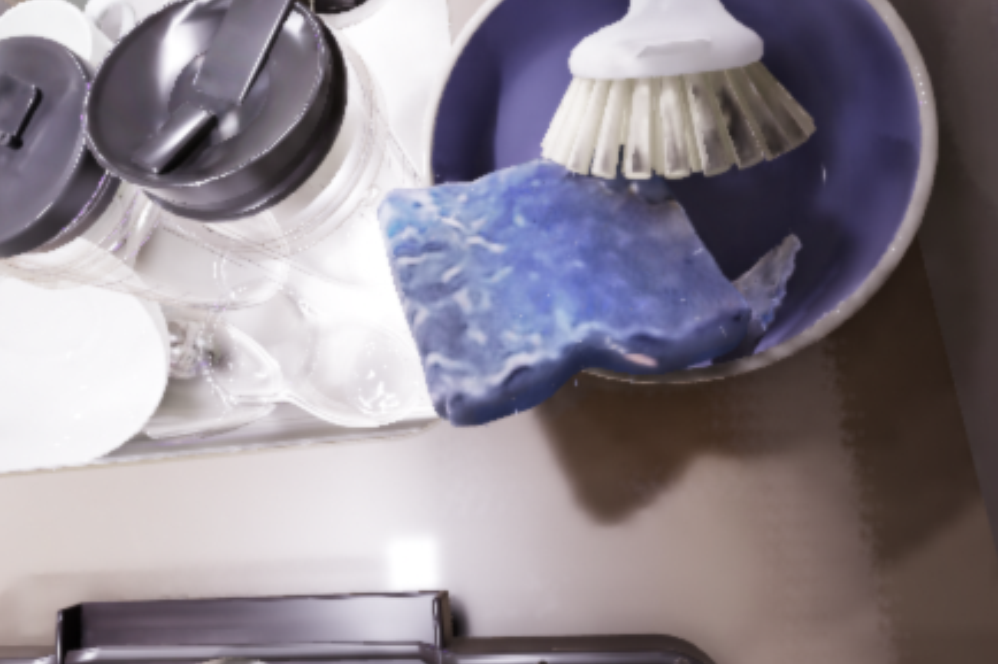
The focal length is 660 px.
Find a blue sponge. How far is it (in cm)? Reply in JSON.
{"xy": [601, 265], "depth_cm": 15.7}
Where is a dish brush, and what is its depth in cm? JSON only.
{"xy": [633, 83], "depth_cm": 16.4}
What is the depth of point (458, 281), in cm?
15.7
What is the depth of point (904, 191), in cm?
16.4
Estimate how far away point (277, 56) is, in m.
0.246
